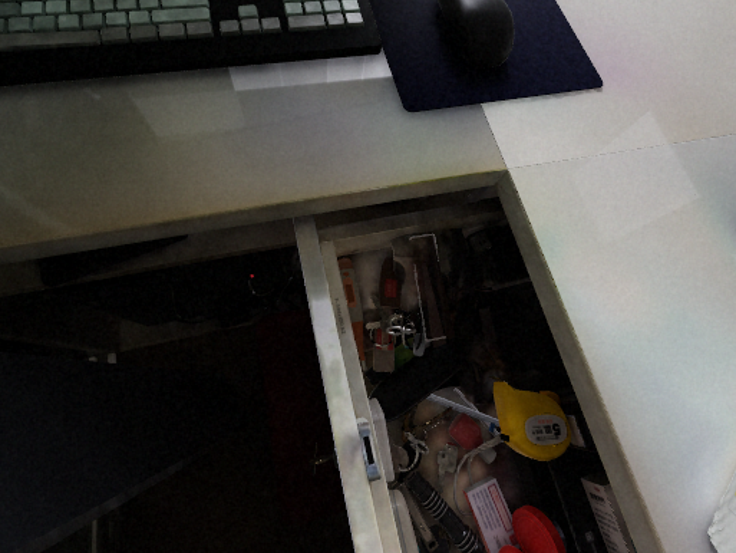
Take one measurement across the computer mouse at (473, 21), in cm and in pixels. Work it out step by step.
Real size ≈ 5.6 cm
Edge pixels: (450, 31), (509, 8)
Size in the image = √((509 - 450)² + (31 - 8)²) = 63 px
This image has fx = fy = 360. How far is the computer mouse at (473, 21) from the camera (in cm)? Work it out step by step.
Depth = focal length · real size / size in the image = 360 · 5.6 / 63 = 32.0 cm
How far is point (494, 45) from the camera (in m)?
0.332
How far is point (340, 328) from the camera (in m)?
0.359
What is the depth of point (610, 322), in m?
0.277
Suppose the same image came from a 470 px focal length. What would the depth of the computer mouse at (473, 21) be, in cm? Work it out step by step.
Depth = focal length · real size / size in the image = 470 · 5.6 / 63 = 41.8 cm
